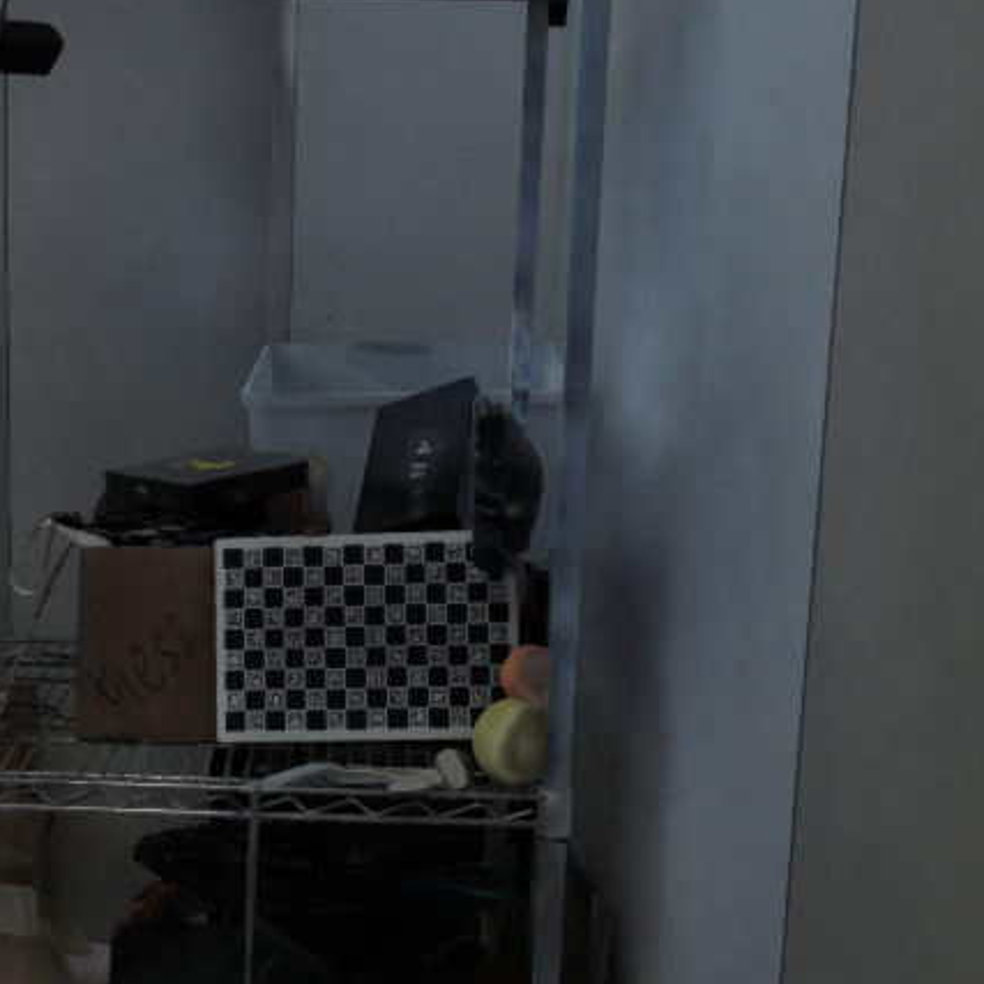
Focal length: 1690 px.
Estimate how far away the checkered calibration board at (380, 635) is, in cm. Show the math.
Actual size: about 30.1 cm
Opposite edges: (216, 639), (518, 633)
Size in the image = sqrt((518 - 216)^2 + (639 - 633)^2) = 302 px
Depth = focal length * actual size / size in the image = 1690 * 30.1 / 302 = 168.4 cm
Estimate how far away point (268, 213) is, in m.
2.651
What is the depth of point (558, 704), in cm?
158.5
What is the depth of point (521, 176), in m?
1.996
